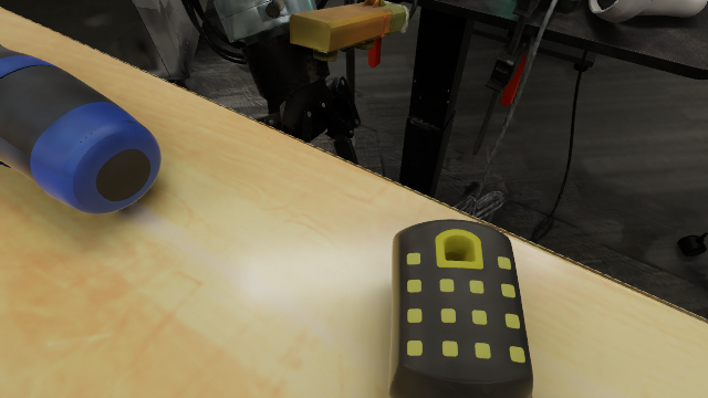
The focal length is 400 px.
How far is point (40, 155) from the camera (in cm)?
11.0
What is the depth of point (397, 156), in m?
1.301
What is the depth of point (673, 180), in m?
1.229
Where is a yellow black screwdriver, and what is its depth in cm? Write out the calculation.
Position in the image: (456, 283)
Opposite edges: (391, 308), (521, 308)
Apparent size = 521 - 391 = 130 px
Real size ≈ 2.7 cm
Distance = focal length · real size / apparent size = 400 · 2.7 / 130 = 8.3 cm
